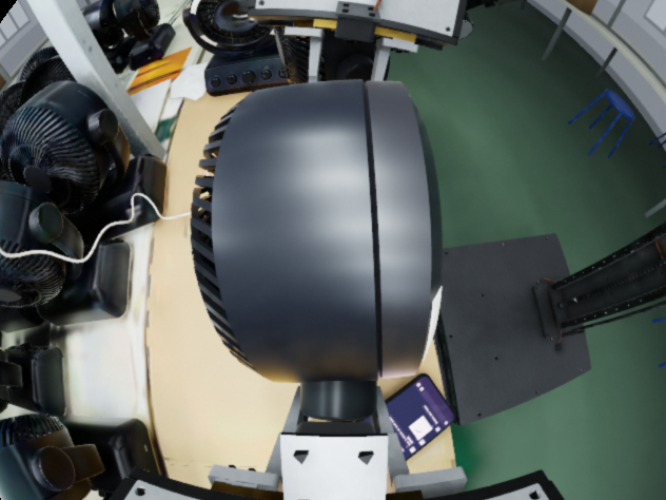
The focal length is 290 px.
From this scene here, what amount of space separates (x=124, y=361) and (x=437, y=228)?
44.0 centimetres

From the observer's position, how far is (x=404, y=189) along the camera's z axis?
8.7 centimetres

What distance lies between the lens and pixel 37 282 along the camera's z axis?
19.9cm

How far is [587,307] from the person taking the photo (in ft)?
1.84

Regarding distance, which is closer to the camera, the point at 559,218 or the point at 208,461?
the point at 208,461

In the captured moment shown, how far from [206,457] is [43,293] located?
29.0 cm

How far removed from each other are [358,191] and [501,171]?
1622mm

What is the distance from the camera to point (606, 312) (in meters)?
0.46

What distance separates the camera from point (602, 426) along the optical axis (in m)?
0.80

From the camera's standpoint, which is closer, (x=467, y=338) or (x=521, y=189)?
(x=467, y=338)

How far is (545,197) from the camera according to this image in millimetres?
1297

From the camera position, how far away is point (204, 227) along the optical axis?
95mm

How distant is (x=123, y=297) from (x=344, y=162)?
403mm

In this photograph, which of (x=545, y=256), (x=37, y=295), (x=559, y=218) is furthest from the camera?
(x=559, y=218)

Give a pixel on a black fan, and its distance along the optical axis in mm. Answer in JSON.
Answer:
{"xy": [286, 272], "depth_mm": 92}

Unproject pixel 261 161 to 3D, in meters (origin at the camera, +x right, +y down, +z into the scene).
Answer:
(-0.024, -0.030, 0.093)

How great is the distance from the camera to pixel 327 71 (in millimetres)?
247

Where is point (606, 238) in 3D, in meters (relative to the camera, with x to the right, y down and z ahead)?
(1.682, -0.089, 1.197)
